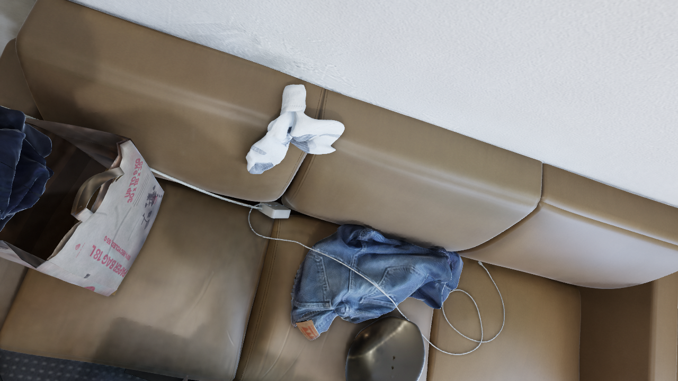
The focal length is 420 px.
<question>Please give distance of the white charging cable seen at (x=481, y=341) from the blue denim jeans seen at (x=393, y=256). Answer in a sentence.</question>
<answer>I get 0.450 meters.</answer>
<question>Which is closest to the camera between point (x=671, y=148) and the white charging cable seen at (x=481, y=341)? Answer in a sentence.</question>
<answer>Point (x=671, y=148) sits closer.</answer>
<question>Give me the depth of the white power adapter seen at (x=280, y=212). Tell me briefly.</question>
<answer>1.266 meters from the camera.</answer>
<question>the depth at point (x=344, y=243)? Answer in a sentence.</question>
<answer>It's about 1.156 meters away.</answer>
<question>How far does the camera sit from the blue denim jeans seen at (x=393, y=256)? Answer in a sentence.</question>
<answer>The depth is 1.185 meters.</answer>
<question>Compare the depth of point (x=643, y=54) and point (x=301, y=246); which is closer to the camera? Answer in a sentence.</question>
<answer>Point (x=643, y=54) is closest.</answer>
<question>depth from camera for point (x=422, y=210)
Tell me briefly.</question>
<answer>Depth: 1.072 meters.</answer>
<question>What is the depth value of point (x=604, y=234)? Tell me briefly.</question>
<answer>Roughly 1.112 meters.</answer>
